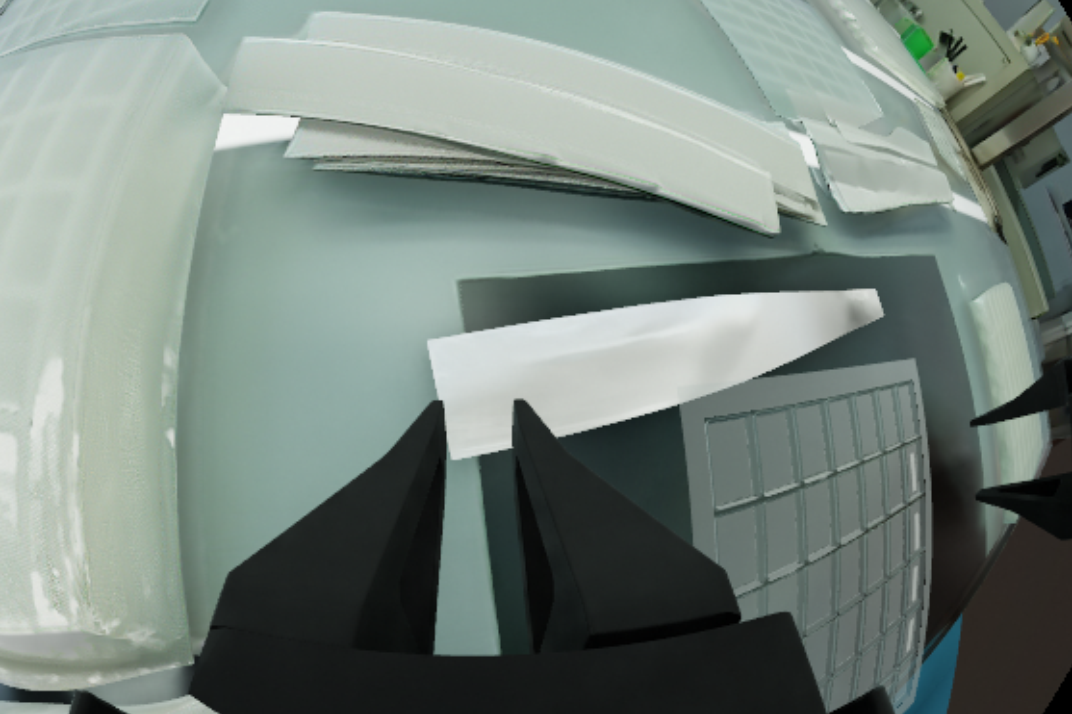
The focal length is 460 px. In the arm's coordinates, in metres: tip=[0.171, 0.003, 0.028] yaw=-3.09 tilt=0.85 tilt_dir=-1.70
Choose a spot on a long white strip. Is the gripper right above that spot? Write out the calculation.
Long white strip: at (562, 374)
Spot straight below the gripper: (458, 428)
Offset right in the image ≈ 0.039 m
Offset up in the image ≈ 0.020 m
Image right, in the arm's axes = (cos(yaw), sin(yaw)) = (cos(-3.09), sin(-3.09)) = (-0.999, -0.052)
Image up, in the arm's axes = (-sin(yaw), cos(yaw)) = (0.052, -0.999)
Move = offset right × image right + offset up × image up = 0.039 × (-0.999, -0.052) + 0.020 × (0.052, -0.999) = (-0.038, -0.022) m
Goal = tip + move = (0.171, 0.003) + (-0.038, -0.022) = (0.133, -0.019) m
Length of the move = √((-0.038)² + (-0.022)²) = 0.044 m
Lined up (within 0.02 m)? 0.044 ≥ 0.02, so no
